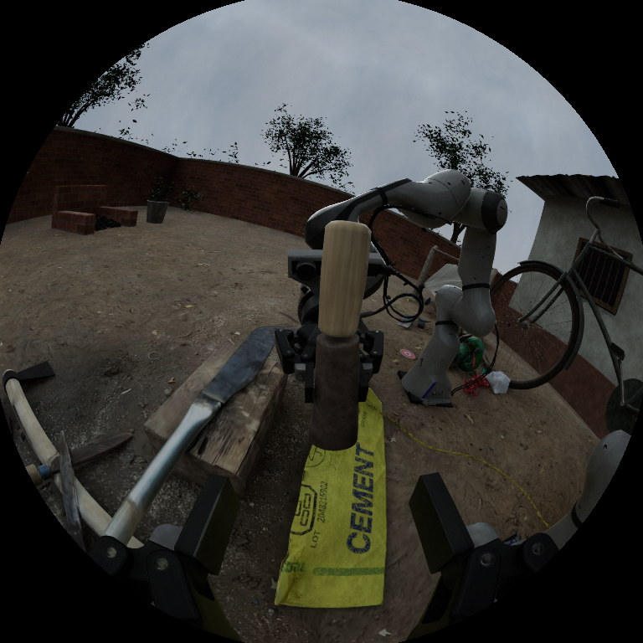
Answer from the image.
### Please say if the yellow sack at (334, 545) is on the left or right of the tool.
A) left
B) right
B) right

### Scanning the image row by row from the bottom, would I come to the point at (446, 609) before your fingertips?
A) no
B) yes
B) yes

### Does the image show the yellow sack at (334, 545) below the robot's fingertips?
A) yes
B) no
A) yes

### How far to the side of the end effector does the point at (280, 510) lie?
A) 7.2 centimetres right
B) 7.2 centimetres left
B) 7.2 centimetres left

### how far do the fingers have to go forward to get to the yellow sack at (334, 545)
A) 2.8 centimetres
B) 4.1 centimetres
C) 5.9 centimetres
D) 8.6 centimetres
D) 8.6 centimetres

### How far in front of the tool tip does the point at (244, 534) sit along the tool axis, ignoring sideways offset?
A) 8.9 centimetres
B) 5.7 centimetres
A) 8.9 centimetres

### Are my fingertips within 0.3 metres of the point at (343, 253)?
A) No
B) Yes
B) Yes

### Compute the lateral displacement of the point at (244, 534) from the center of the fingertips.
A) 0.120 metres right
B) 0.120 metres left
B) 0.120 metres left

